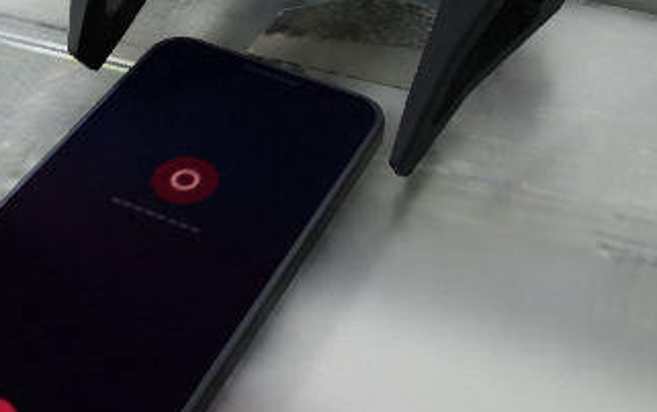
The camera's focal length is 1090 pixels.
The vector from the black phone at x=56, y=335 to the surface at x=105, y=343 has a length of 0.4 inches.
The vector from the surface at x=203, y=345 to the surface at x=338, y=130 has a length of 3.1 inches.
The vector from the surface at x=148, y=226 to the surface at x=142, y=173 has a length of 0.7 inches.
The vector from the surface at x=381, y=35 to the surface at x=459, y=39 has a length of 3.1 inches.
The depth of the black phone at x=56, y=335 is 10.0 inches.
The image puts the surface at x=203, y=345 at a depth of 9.9 inches.
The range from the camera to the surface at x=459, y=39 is 10.5 inches.
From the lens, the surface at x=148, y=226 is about 10.9 inches away.
